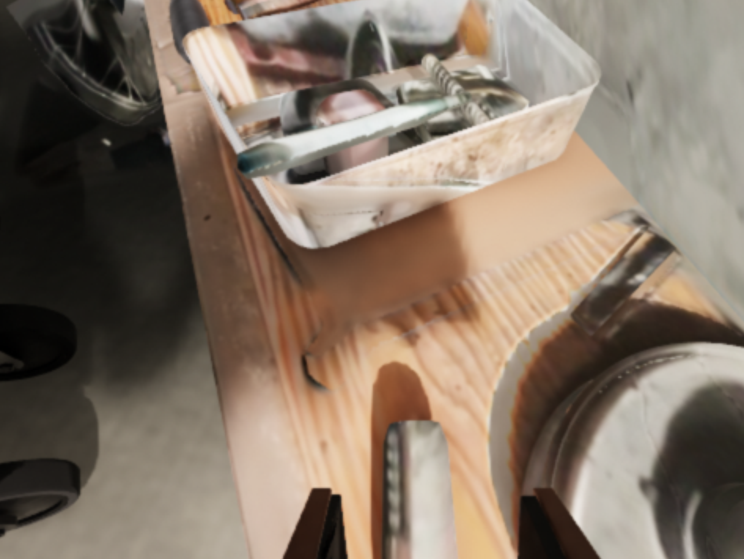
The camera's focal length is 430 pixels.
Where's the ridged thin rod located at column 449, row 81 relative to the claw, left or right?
Right
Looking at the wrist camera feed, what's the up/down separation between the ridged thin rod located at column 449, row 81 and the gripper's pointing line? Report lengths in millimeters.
Up by 145 mm
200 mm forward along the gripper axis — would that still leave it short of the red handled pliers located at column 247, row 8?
Yes
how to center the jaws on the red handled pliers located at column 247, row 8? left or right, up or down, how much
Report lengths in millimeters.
Left by 122 mm, then up by 222 mm
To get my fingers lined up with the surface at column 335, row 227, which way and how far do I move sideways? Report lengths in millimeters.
Left by 39 mm
